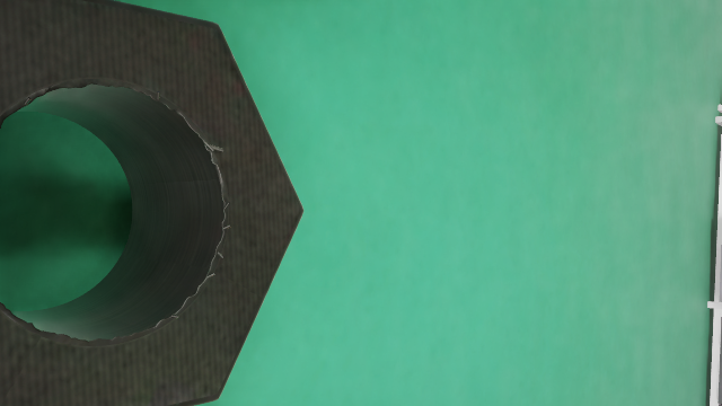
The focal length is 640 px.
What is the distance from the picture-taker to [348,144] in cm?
26.4

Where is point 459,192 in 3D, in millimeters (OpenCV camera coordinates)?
(49, -5, 314)

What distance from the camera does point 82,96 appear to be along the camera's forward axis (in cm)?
14.1

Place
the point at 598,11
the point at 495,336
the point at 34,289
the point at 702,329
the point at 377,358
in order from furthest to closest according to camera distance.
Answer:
the point at 702,329
the point at 598,11
the point at 495,336
the point at 377,358
the point at 34,289

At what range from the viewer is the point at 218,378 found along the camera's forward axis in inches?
5.64

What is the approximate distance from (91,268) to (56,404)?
8.0 centimetres

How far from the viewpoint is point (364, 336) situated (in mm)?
271

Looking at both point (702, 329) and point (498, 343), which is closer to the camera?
point (498, 343)

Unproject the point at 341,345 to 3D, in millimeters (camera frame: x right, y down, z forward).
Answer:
(-8, 59, 261)

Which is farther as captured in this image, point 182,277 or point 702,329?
point 702,329

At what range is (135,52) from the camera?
0.131m

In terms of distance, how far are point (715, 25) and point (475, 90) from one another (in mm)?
358

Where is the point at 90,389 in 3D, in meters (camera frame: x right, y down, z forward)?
(-0.053, 0.036, 0.124)

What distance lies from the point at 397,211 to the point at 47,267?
0.147 meters

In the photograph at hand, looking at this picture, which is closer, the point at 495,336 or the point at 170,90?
the point at 170,90

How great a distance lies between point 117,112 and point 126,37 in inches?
1.03

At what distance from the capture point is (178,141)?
148 mm

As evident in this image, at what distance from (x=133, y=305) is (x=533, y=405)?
272 mm

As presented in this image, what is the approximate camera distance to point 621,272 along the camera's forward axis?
0.432 m

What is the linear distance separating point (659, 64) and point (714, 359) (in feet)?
0.825

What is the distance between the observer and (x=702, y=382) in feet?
1.747

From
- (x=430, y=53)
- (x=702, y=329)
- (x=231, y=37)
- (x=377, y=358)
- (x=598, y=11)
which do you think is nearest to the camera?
(x=231, y=37)

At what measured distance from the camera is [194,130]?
14.0 cm
